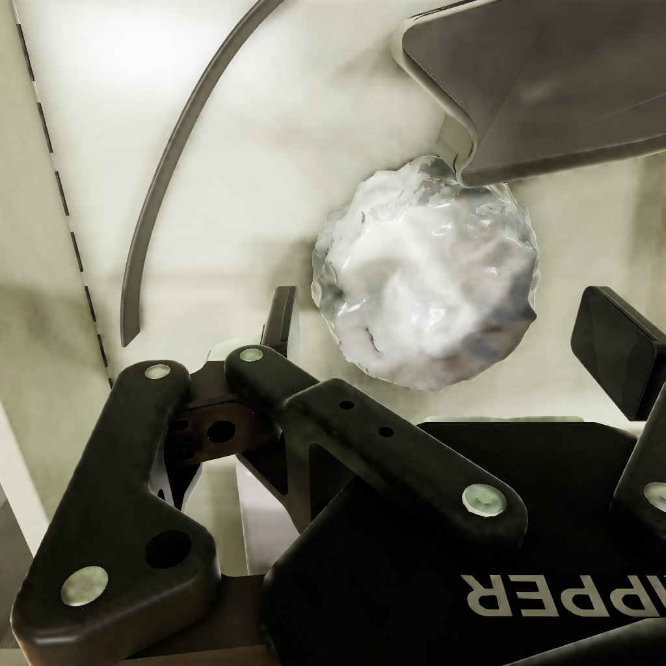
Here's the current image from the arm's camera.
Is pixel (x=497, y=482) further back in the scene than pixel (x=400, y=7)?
nope
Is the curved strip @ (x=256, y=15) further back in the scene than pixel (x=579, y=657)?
yep
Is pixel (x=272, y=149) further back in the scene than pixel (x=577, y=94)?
yep
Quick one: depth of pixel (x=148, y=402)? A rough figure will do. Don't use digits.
nine centimetres
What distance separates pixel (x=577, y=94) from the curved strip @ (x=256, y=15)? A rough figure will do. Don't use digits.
eight centimetres
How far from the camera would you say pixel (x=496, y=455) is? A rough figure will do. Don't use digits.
eight centimetres
